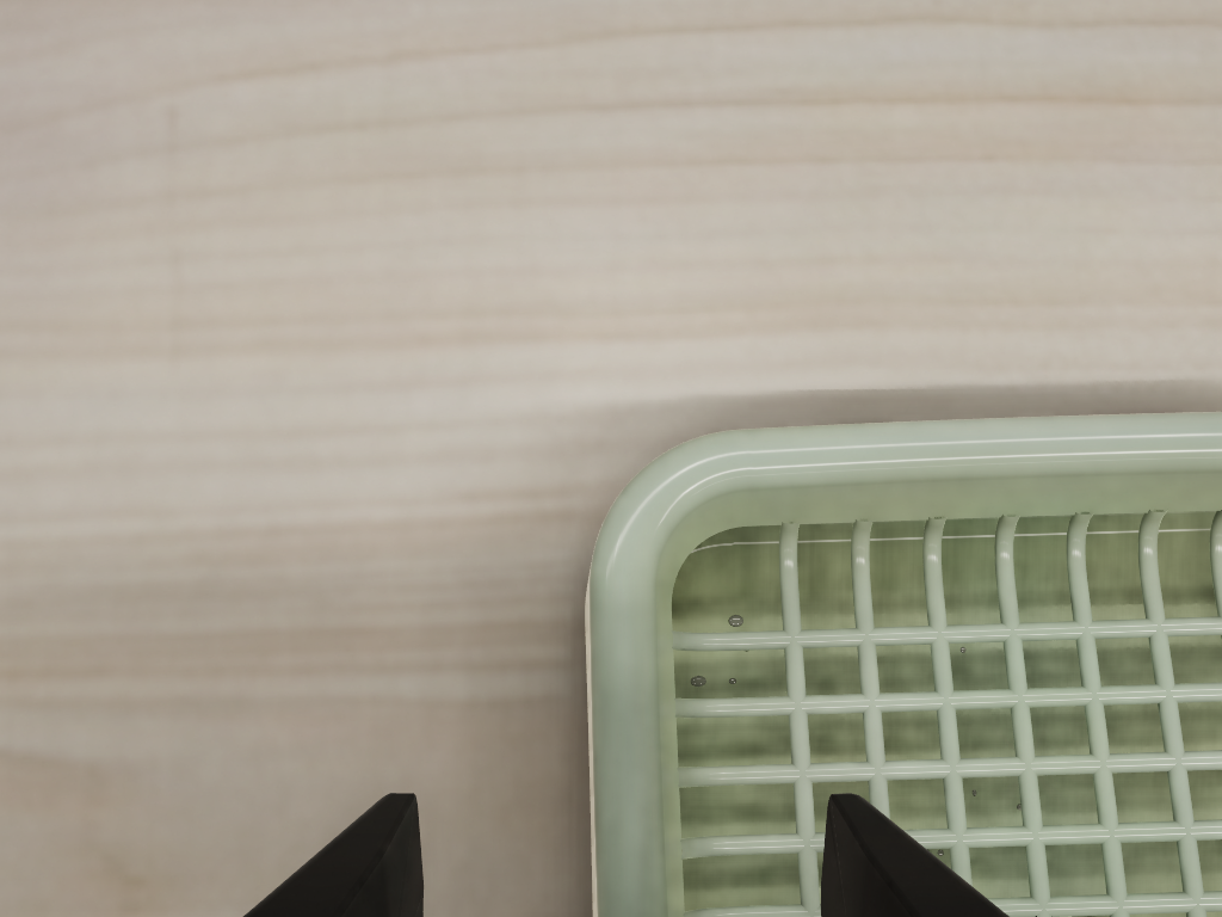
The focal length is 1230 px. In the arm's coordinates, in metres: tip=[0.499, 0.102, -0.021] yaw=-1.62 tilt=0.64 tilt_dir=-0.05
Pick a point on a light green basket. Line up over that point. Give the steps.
Light green basket: pixel (871, 480)
Spot straight below the gripper: (621, 834)
Error right in the image ≈ 0.032 m
Error up in the image ≈ 0.043 m
Image right, in the arm's axes = (cos(yaw), sin(yaw)) = (cos(-1.62), sin(-1.62)) = (-0.049, -0.999)
Image up, in the arm's axes = (-sin(yaw), cos(yaw)) = (0.999, -0.049)
Move = error right × image right + error up × image up = 0.032 × (-0.049, -0.999) + 0.043 × (0.999, -0.049) = (0.041, -0.034) m
Goal = tip + move = (0.499, 0.102) + (0.041, -0.034) = (0.540, 0.068) m
Distance to move = √(0.041² + (-0.034)²) = 0.053 m
Lined up before the move (within 0.02 m)? 0.053 ≥ 0.02, so no
